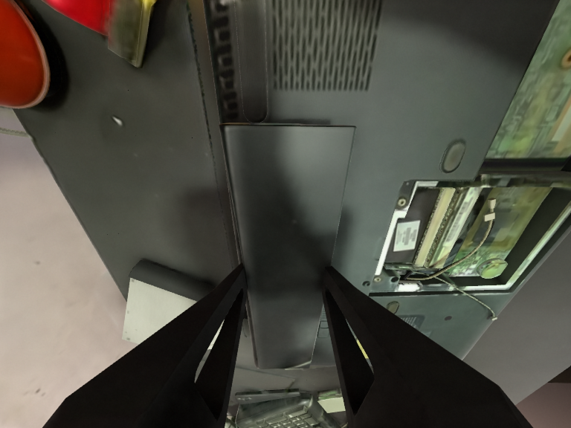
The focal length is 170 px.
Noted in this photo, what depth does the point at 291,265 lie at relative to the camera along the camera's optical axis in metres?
0.094

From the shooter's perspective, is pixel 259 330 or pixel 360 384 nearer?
pixel 360 384

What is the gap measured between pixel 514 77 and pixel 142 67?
0.669ft

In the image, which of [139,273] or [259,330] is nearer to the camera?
[259,330]

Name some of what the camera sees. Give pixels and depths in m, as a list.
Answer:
- dark grey rectangular panel [282,227]: 0.081 m
- thin cream antenna wire [490,201]: 0.108 m

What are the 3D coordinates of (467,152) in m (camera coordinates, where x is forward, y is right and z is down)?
(0.093, 0.099, -0.034)

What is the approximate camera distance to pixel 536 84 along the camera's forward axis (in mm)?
92

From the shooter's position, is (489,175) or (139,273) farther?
(139,273)

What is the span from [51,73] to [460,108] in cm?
24.0

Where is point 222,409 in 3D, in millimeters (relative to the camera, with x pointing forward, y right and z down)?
(68, -25, 79)

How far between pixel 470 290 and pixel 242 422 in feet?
1.389

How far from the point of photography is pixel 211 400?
6.9cm

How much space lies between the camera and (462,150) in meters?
0.091

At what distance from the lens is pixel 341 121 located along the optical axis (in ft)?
0.283

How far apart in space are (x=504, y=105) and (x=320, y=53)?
0.310ft

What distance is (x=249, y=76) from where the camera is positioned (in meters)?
0.078

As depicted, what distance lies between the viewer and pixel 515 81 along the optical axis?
79 mm

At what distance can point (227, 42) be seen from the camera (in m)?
0.073
